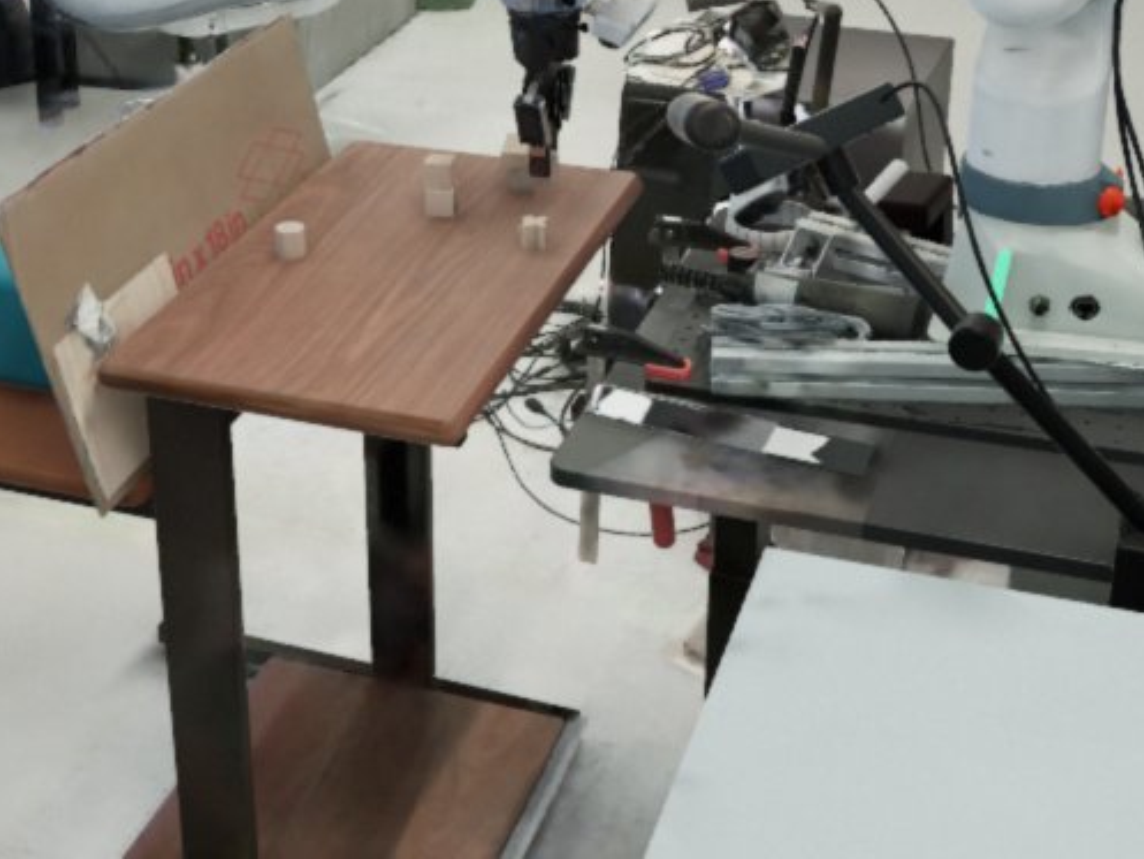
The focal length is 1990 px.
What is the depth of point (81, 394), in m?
1.795
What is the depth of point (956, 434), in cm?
166.0
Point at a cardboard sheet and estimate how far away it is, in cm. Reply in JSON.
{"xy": [148, 194], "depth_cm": 193.7}
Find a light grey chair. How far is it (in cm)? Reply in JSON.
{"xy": [113, 19], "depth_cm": 390.9}
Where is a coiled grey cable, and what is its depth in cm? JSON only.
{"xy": [781, 321], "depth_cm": 170.5}
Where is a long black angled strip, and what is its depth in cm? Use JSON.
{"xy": [737, 427], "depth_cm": 166.8}
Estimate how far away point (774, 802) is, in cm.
108.8
